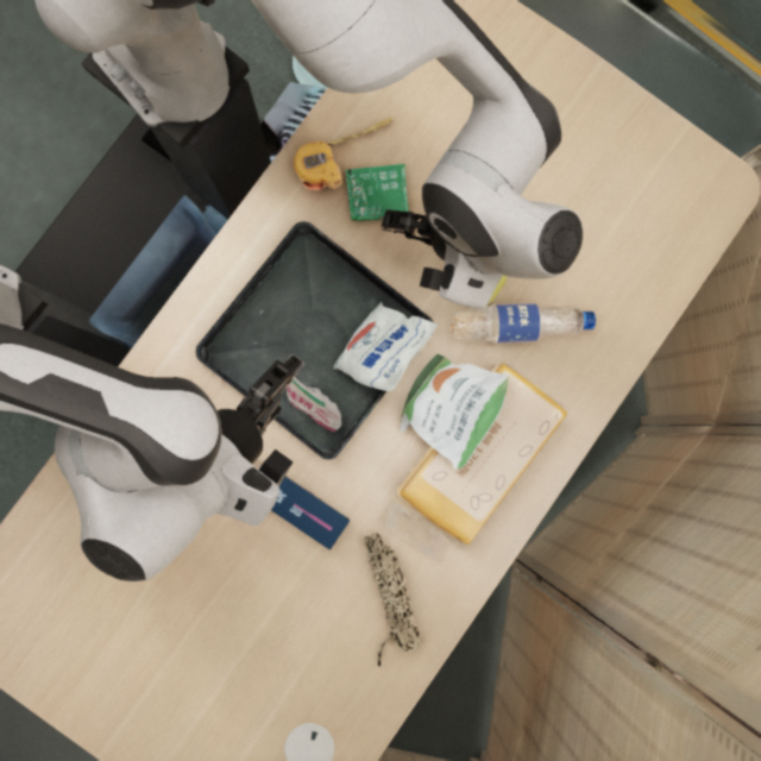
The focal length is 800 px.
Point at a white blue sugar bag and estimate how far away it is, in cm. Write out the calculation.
Location: (378, 341)
Endpoints: (361, 384), (404, 315)
Apparent size = √((404 - 361)² + (384 - 315)²) = 81 px
Actual size ≈ 12.6 cm
Depth = focal length · actual size / apparent size = 800 · 12.6 / 81 = 124.4 cm
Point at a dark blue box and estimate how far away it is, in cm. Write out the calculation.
Location: (326, 532)
Endpoints: (297, 528), (318, 497)
Apparent size = √((318 - 297)² + (528 - 497)²) = 37 px
Actual size ≈ 5.7 cm
Depth = focal length · actual size / apparent size = 800 · 5.7 / 37 = 123.2 cm
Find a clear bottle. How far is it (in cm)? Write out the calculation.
Location: (534, 326)
Endpoints: (449, 326), (583, 320)
Apparent size = √((583 - 449)² + (326 - 320)²) = 134 px
Actual size ≈ 20.9 cm
Depth = focal length · actual size / apparent size = 800 · 20.9 / 134 = 124.8 cm
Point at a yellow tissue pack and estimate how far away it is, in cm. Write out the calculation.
Location: (517, 446)
Endpoints: (412, 544), (534, 383)
Apparent size = √((534 - 412)² + (544 - 383)²) = 202 px
Actual size ≈ 31.4 cm
Depth = focal length · actual size / apparent size = 800 · 31.4 / 202 = 124.4 cm
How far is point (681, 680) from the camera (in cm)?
102.5
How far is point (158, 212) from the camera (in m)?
1.950
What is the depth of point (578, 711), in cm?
137.5
